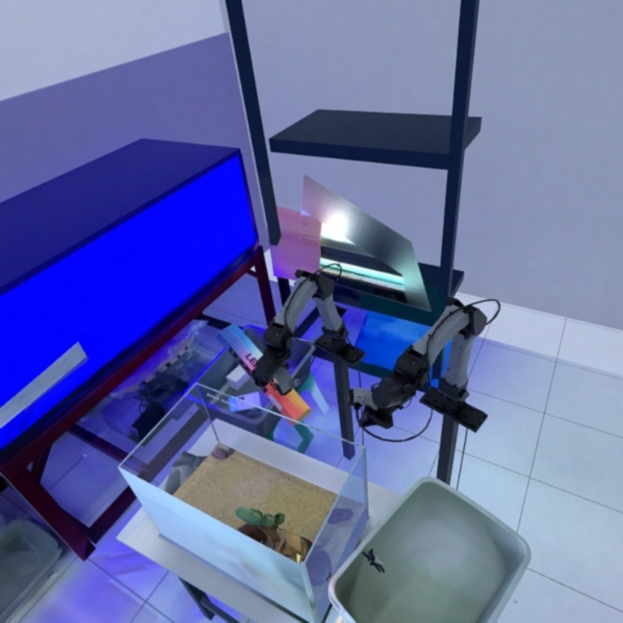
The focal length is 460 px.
Question: Tell me how far into the scene the glass aquarium tank @ column 196, row 492 sits, measured from the camera. (in m) Return JSON.
Answer: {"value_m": 1.32}

Question: Compare the depth of the spot at pixel column 10, row 540 and the spot at pixel column 290, row 484; which is closer to the camera? Return JSON.
Answer: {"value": "spot at pixel column 290, row 484"}

Question: What's the as-the-crow-flies distance from the glass aquarium tank @ column 196, row 492 to the spot at pixel column 10, row 540 (m)? Return JSON.
Answer: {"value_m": 1.37}

Question: camera to the spot at pixel column 384, row 386 distance pls
(in m) Return JSON.
Answer: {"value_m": 1.15}

Question: Give the depth of the spot at pixel column 326, row 324 relative to the camera. (in m) Return JSON.
Answer: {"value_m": 1.69}

Question: Please identify which of the spot at pixel column 319, row 496 and the spot at pixel column 288, row 234 is nearest the camera. Return JSON.
Answer: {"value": "spot at pixel column 319, row 496"}

Question: Please determine how far apart the spot at pixel column 384, row 386 and the spot at pixel column 288, row 234 are. (in m) Return JSON.
Answer: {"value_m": 1.36}

